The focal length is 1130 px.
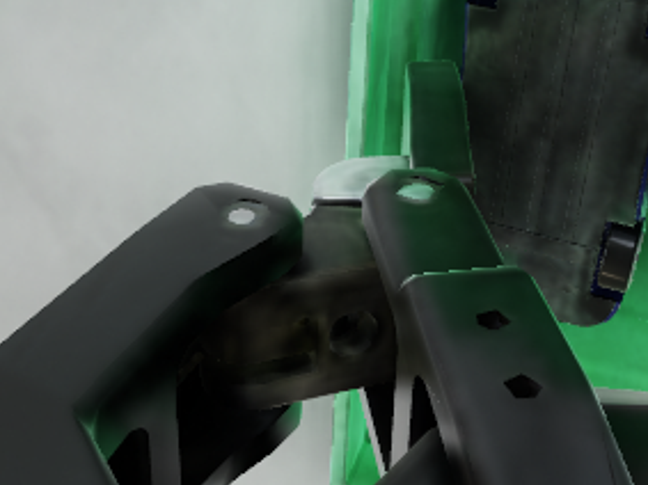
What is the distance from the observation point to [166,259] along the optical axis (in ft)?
0.36

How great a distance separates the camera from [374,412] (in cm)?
12.6

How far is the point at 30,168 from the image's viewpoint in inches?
6.92

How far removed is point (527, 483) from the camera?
0.08 meters

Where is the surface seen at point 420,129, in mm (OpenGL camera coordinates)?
(12, 14, -141)

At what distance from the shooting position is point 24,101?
0.17 meters

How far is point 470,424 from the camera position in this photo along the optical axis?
0.08 meters

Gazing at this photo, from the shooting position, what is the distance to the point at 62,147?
0.17 m

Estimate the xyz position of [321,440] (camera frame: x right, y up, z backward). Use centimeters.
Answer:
(0.0, -3.7, -21.8)

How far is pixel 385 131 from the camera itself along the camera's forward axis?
6.72 inches

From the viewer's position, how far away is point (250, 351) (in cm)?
12.0
